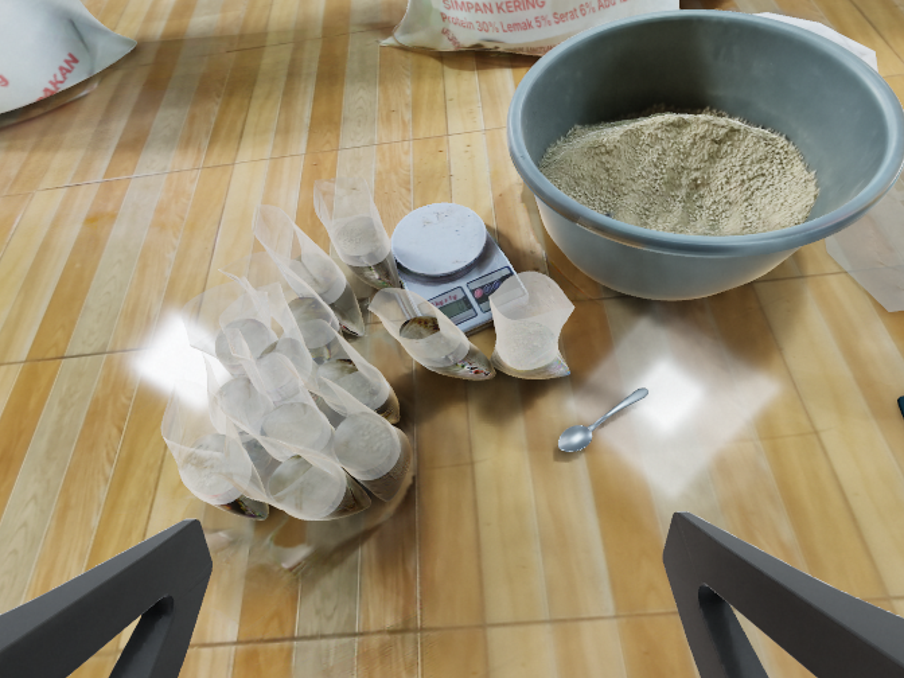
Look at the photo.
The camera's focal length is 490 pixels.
Image vertical correction to aim the fingers at the point at (x=476, y=596):
down
the filled translucent bag @ (x=334, y=498) lateral position vs fingertips (millimetres):
left: 106
side offset from the fingertips to the point at (x=476, y=596) (millimetres):
right: 33
finger-to-point at (x=466, y=634) gap (millimetres):
446
